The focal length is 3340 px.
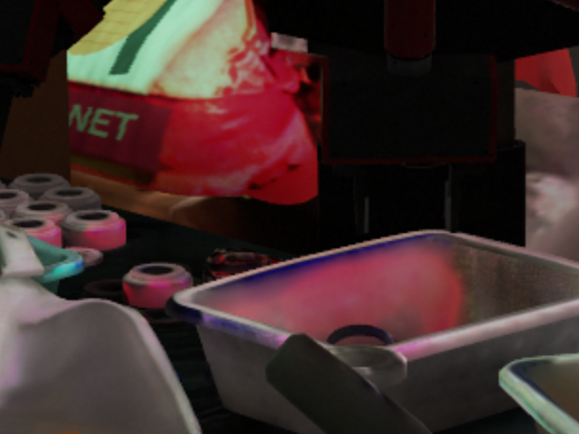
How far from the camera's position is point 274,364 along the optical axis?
2264 mm

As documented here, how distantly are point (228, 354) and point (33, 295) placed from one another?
238 millimetres

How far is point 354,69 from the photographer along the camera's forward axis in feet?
9.372

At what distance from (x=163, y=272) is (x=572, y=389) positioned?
2.325 feet

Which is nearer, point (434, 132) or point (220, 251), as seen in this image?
point (434, 132)

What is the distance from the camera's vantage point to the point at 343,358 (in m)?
2.391

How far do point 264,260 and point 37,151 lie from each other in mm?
1217

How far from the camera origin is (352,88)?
284.4 cm

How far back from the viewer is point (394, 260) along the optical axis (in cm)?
308.4

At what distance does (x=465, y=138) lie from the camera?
2873 millimetres

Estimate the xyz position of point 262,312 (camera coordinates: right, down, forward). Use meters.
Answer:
(-0.024, 0.085, 2.977)

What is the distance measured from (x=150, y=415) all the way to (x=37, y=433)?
4.34 inches

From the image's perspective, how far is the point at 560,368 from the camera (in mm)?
2675

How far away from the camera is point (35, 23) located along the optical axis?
319.1 centimetres

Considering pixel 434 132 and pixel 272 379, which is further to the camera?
pixel 434 132

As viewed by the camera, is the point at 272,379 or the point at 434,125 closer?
the point at 272,379

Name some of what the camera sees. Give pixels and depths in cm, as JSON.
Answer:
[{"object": "white plastic scoop", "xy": [39, 360], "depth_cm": 298.3}]

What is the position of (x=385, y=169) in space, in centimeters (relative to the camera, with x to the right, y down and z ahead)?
(9.8, -4.9, 342.8)
